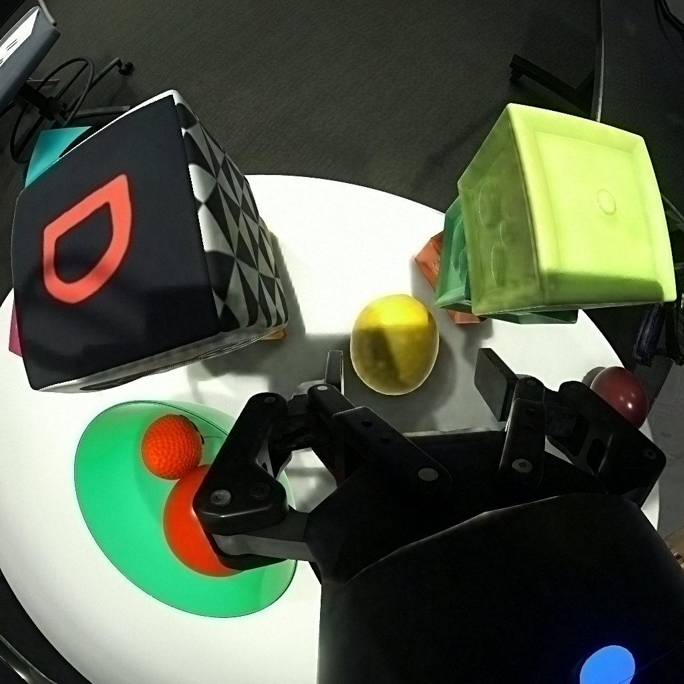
which direction should the robot hand go, and how much, to face the yellow fruit located at (379, 344) straight on
In centimeters, please. Just 1.6 cm left and 0.7 cm up.
Sideways distance, fingertips to the spot at (566, 336)? In centimeters, please. 13.8 cm right or so.
Could you tell me the side and height adjustment to line the gripper up with the spot at (414, 326)? In centimeters, please. 0.3 cm right and 1.7 cm up, then it's aligned.
Based on the wrist camera, what up or down move of the end effector aligns it with the spot at (395, 210)? In centimeters, please. Roughly 7.7 cm up.
What's the forward offset of the yellow fruit located at (379, 344) from the fingertips along the tool axis? In centimeters, please. Estimated 0.6 cm.
Determine the axial distance between the fingertips and the spot at (414, 326). In centimeters, please. Looks like 0.7 cm.
By how much should the gripper move forward to bring its tips level with the spot at (395, 210)? In centimeters, please. 8.5 cm ahead.
Moving forward 3 cm along where it's aimed, does the hand stay short of the spot at (566, 336)? Answer yes or no. Yes.
